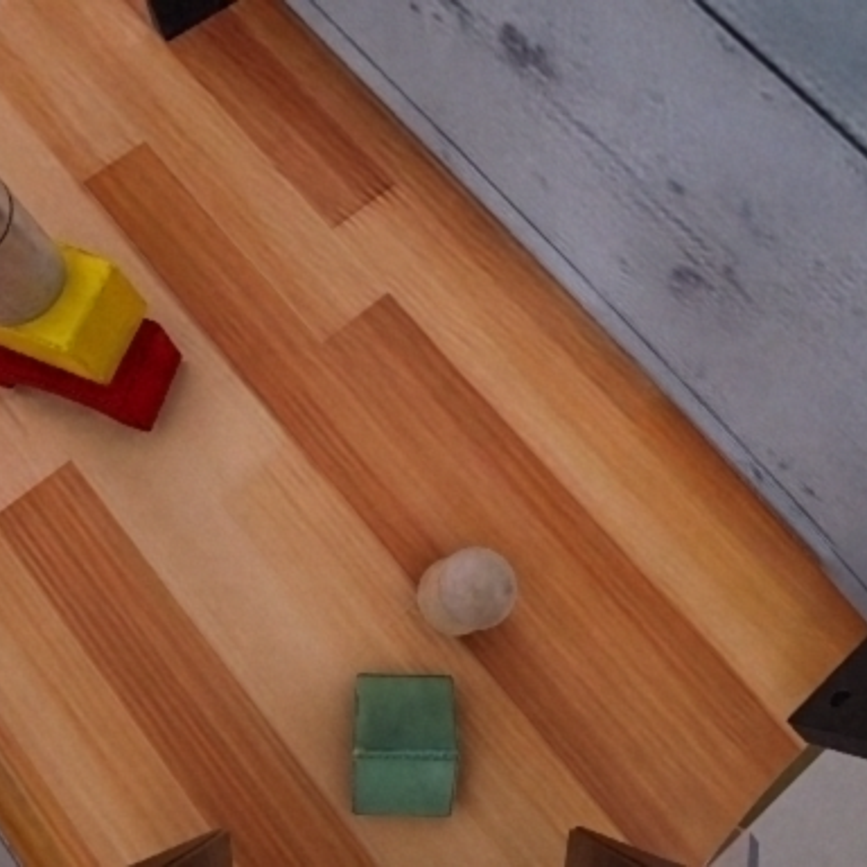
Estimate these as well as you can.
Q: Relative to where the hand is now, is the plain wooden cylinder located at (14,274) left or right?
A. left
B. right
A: A. left
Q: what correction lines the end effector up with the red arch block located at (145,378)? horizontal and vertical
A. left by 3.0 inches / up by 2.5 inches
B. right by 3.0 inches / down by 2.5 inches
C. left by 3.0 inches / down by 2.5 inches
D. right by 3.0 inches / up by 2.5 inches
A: A. left by 3.0 inches / up by 2.5 inches
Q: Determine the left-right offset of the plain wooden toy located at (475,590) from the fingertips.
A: Right by 0.7 inches.
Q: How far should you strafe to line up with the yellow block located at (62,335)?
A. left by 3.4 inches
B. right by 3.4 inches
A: A. left by 3.4 inches
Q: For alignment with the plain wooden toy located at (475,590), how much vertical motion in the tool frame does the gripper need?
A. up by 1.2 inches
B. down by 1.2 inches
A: A. up by 1.2 inches
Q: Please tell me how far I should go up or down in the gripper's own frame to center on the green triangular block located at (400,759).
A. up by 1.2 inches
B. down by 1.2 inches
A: B. down by 1.2 inches
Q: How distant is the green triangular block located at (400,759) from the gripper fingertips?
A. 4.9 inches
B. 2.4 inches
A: B. 2.4 inches
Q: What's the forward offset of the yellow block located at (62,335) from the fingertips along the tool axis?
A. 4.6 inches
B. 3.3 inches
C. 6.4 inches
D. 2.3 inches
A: B. 3.3 inches
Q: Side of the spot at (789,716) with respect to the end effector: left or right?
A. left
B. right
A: B. right
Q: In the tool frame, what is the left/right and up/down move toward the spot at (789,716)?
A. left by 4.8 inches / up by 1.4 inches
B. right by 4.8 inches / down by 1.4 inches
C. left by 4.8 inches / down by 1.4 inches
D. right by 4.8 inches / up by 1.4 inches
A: B. right by 4.8 inches / down by 1.4 inches
